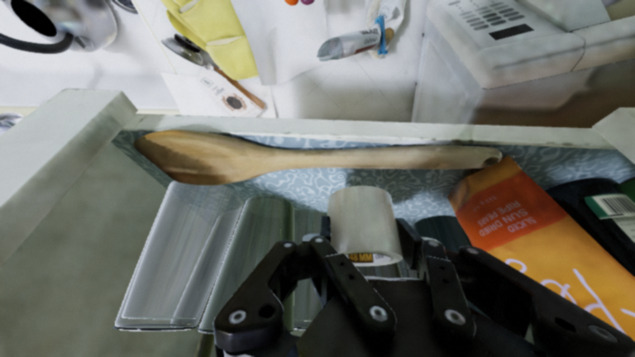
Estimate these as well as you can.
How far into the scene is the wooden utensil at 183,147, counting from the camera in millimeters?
168
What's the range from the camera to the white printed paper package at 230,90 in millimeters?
503
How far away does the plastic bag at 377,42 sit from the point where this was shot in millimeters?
312
